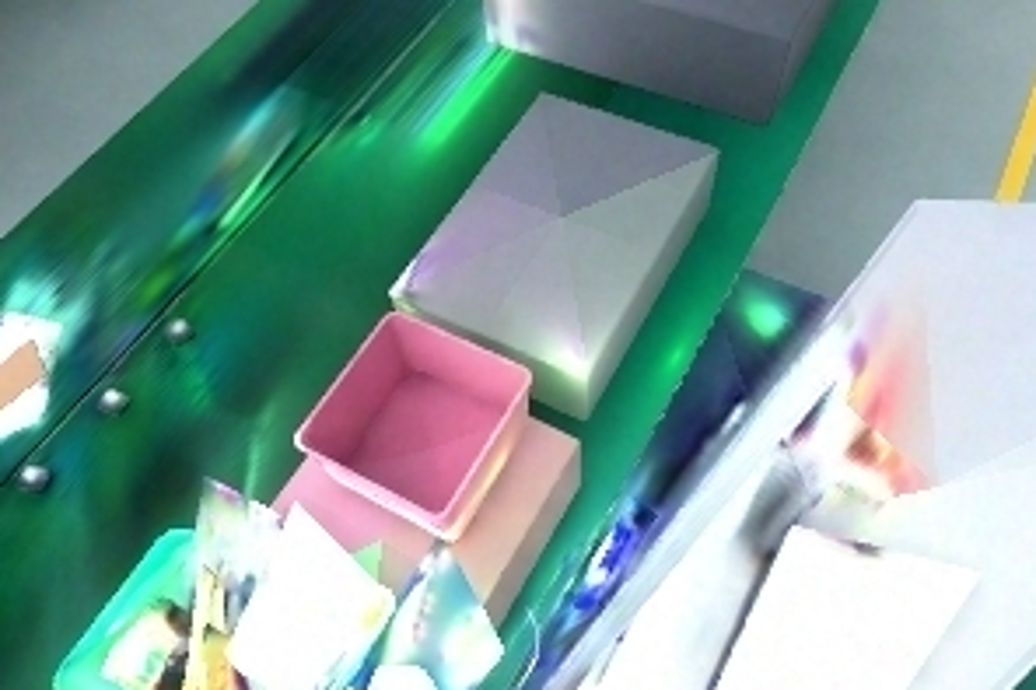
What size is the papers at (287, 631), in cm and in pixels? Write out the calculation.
Real size ≈ 17.0 cm
Edge pixels: (255, 679), (345, 550)
Size in the image = sqrt((345 - 255)^2 + (679 - 550)^2) = 157 px
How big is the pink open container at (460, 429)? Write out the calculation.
Real size ≈ 22.6 cm
Edge pixels: (343, 371), (503, 467)
Size in the image = sqrt((503 - 343)^2 + (467 - 371)^2) = 187 px
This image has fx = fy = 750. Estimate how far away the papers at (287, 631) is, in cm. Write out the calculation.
Depth = focal length * real size / size in the image = 750 * 17.0 / 157 = 81.2 cm
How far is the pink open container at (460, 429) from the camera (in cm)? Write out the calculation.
Depth = focal length * real size / size in the image = 750 * 22.6 / 187 = 90.6 cm
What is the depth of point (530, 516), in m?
0.919
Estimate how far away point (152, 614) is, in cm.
87.4
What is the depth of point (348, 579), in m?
0.845
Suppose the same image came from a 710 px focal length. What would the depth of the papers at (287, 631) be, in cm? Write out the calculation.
Depth = focal length * real size / size in the image = 710 * 17.0 / 157 = 76.9 cm
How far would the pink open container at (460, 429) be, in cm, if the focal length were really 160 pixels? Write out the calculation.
Depth = focal length * real size / size in the image = 160 * 22.6 / 187 = 19.3 cm
